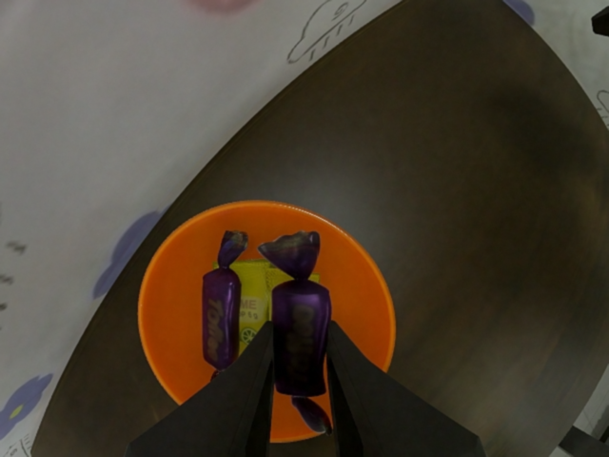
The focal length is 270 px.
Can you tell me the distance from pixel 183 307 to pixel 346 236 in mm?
97

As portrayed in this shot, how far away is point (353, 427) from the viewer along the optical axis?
7.5 centimetres

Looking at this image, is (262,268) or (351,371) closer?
(351,371)

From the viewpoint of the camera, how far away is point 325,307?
0.098 metres

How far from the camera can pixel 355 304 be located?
0.135m

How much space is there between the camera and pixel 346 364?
0.068 meters

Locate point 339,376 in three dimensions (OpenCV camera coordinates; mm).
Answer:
(11, 45, 74)

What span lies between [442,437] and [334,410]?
0.177 feet

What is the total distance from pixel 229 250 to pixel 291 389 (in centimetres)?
6.7

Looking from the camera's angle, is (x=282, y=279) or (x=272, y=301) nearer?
(x=272, y=301)

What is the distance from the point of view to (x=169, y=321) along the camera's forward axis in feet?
0.415

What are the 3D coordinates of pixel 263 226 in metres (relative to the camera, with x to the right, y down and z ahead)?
(-0.020, -0.001, 0.132)

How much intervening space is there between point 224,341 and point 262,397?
41mm

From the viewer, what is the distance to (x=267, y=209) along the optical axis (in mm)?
115

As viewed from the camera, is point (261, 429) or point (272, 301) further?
point (272, 301)

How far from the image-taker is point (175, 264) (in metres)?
0.123

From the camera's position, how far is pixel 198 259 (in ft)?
0.441
